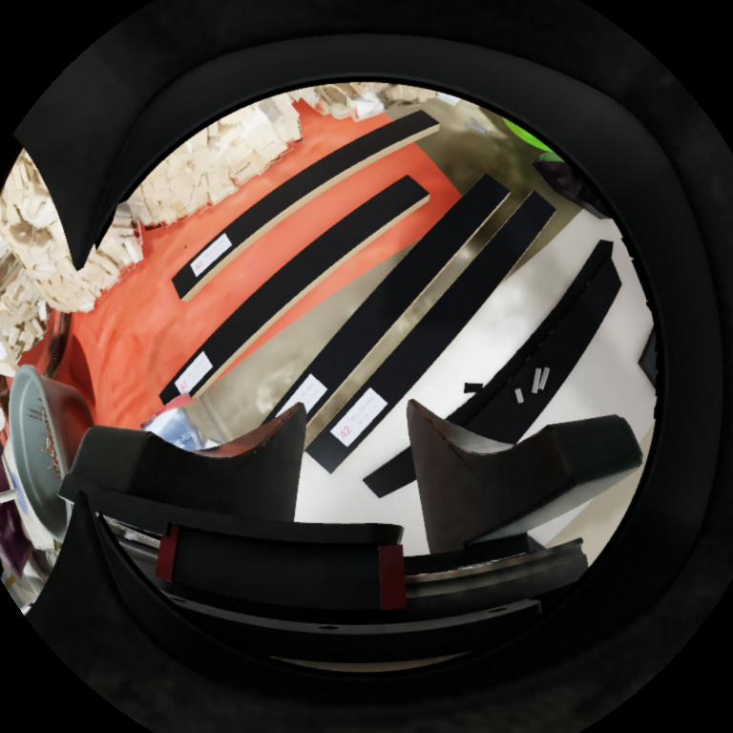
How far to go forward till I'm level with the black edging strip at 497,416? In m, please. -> 0.06
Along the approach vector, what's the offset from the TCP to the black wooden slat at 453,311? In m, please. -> 0.15
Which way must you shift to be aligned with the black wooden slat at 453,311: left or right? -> right
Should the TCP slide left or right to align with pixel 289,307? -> left
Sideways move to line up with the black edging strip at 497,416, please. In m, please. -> 0.15 to the right
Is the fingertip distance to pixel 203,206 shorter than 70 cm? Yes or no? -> yes
